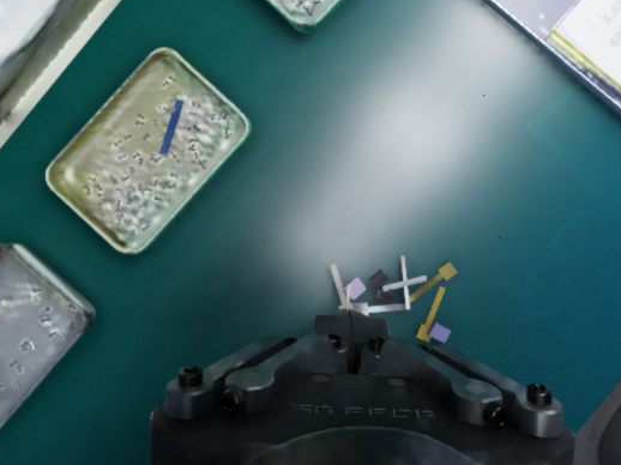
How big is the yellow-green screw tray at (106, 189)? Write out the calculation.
Real size ≈ 9.1 cm
Edges: (85, 221), (211, 83)
Size in the image = sqrt((211 - 85)^2 + (221 - 83)^2) = 187 px
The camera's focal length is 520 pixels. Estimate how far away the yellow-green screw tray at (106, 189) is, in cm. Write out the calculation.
Distance from the camera = focal length * real size / size in the image = 520 * 9.1 / 187 = 25.3 cm
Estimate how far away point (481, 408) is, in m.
0.11
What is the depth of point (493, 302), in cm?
26.3
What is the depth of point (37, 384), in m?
0.25
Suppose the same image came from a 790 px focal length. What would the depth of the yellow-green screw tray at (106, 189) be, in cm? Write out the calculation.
Distance from the camera = focal length * real size / size in the image = 790 * 9.1 / 187 = 38.4 cm
